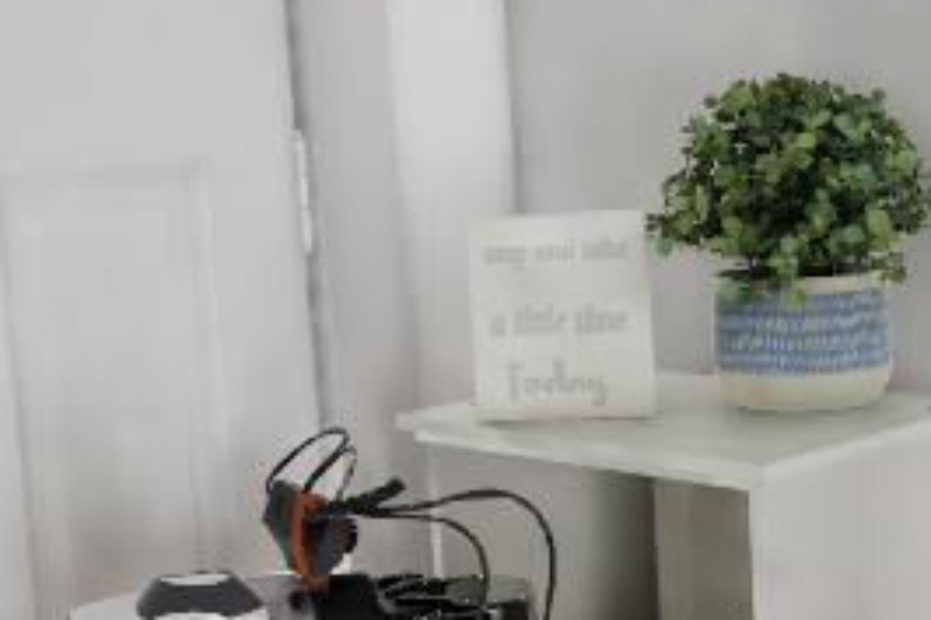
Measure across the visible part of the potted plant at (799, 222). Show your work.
True size: about 26.5 cm
Endpoints: (722, 391), (858, 94)
Apparent size = sqrt((858 - 722)^2 + (391 - 94)^2) = 327 px
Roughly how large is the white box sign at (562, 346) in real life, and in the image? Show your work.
True size: about 17.2 cm
Endpoints: (555, 213), (566, 419)
Apparent size = sqrt((566 - 555)^2 + (419 - 213)^2) = 206 px
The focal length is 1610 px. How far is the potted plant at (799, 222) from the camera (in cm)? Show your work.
Distance = focal length * true size / apparent size = 1610 * 26.5 / 327 = 130.5 cm
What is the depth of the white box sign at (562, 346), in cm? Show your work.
Distance = focal length * true size / apparent size = 1610 * 17.2 / 206 = 134.4 cm
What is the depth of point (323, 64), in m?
1.54
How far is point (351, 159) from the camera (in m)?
1.57
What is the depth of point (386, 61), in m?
1.60
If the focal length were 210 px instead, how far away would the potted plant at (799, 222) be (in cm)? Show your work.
Distance = focal length * true size / apparent size = 210 * 26.5 / 327 = 17.0 cm
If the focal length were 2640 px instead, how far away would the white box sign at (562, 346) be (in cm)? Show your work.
Distance = focal length * true size / apparent size = 2640 * 17.2 / 206 = 220.4 cm
